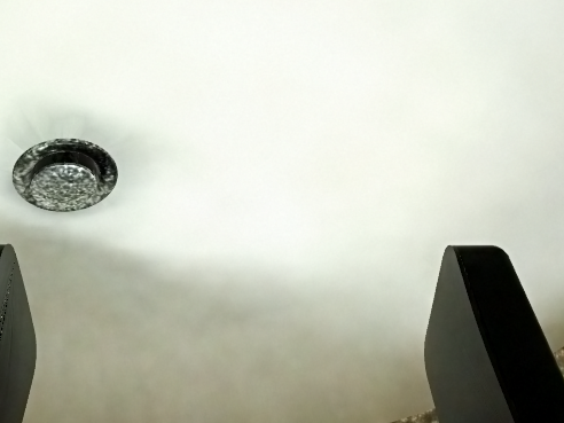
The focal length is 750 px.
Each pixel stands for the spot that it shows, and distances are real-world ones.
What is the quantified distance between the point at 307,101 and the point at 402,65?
0.054 meters

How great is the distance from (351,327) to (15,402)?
37.8cm

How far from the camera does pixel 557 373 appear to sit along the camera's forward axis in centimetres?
7.6

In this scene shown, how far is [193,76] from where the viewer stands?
1.243 ft

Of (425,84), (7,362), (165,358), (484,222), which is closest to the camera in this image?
(7,362)

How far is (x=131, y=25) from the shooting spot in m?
0.346

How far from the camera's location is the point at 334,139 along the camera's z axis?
419 mm

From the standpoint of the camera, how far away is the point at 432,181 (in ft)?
1.393

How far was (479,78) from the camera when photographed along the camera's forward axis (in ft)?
1.216

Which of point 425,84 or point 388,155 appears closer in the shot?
point 425,84

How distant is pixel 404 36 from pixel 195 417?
24.6 centimetres

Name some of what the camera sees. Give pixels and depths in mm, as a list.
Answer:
- sink drain stopper (70, 185): 410 mm

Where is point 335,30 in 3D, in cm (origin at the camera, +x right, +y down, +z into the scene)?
(2.6, -8.8, 36.1)

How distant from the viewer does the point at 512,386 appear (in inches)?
2.94

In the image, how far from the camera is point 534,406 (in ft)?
0.239

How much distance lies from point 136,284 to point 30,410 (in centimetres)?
10.0

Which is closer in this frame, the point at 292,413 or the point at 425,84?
the point at 425,84

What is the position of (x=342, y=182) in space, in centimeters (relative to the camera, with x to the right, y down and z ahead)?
(3.5, -1.7, 44.0)
